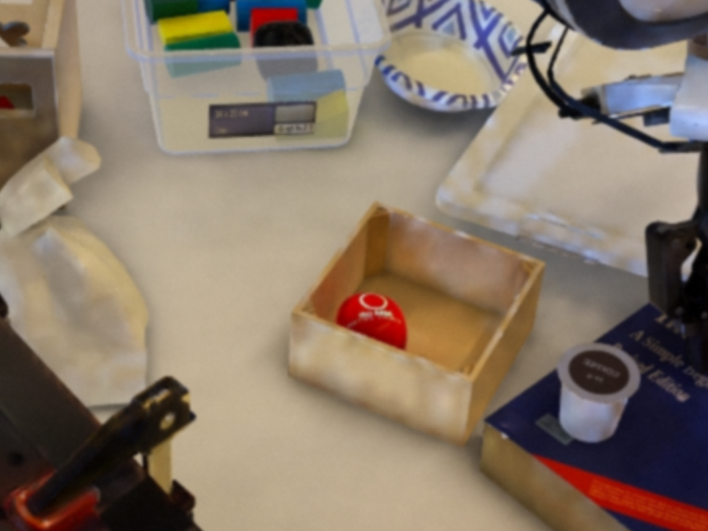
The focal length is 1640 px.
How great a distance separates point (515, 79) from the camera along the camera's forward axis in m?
1.35

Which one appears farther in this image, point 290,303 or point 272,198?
point 272,198

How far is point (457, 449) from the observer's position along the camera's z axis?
1.09 meters

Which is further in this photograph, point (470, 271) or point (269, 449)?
point (470, 271)

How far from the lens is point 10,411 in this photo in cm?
89.7

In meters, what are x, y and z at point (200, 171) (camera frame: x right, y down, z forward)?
(-0.121, -0.074, 1.288)

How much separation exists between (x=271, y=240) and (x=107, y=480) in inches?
15.59

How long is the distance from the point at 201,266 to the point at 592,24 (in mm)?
389

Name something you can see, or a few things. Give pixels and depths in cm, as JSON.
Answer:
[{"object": "wooden box", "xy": [444, 391], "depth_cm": 106.7}, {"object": "short blue cylinder", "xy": [214, 0], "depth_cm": 141.7}]

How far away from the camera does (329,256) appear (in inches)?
48.19

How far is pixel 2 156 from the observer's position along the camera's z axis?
1.21 m

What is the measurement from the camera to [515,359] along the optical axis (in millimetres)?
1157

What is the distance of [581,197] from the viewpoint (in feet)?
4.05

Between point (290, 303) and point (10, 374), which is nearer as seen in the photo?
point (10, 374)

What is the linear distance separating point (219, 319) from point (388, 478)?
18.4cm

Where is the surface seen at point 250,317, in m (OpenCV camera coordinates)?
(-0.074, 0.037, 1.172)

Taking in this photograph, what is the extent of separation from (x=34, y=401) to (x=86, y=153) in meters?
0.32

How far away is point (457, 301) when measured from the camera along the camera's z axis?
1.19 metres
